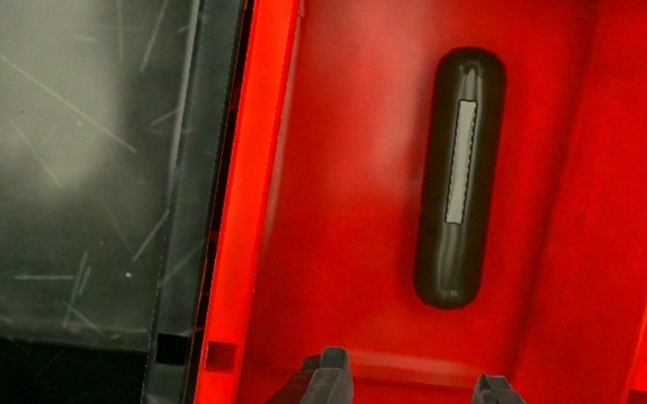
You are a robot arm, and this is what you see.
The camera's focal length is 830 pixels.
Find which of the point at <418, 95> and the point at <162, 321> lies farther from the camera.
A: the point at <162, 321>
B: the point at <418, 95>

B

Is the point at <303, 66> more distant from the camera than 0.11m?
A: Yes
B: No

A

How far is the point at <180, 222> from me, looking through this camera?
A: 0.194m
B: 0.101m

A

